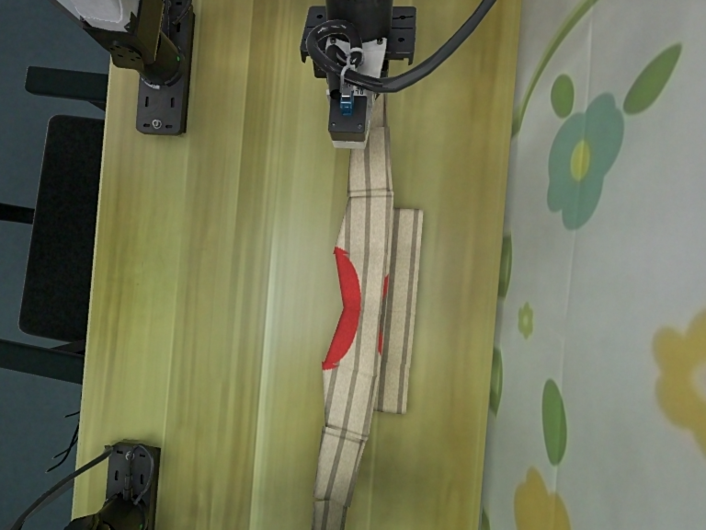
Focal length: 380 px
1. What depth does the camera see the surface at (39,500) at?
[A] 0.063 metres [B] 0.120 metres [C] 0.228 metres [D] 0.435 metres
D
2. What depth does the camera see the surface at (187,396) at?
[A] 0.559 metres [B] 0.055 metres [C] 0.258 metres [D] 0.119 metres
A
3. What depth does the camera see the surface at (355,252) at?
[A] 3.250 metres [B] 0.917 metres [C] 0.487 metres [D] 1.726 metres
C
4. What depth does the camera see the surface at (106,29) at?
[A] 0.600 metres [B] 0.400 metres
B
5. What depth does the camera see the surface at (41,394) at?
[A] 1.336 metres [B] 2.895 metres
A
